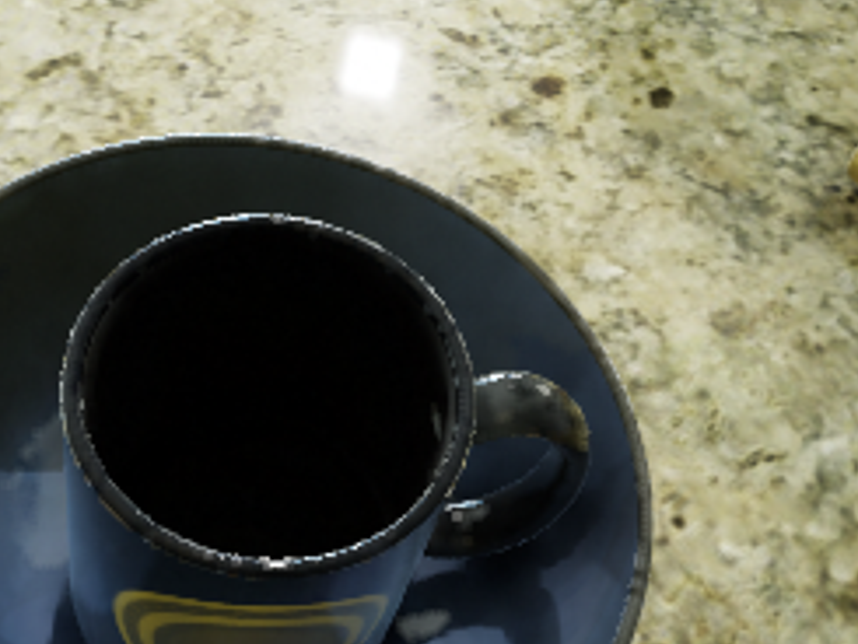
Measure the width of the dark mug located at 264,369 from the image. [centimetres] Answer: 10.7 cm.
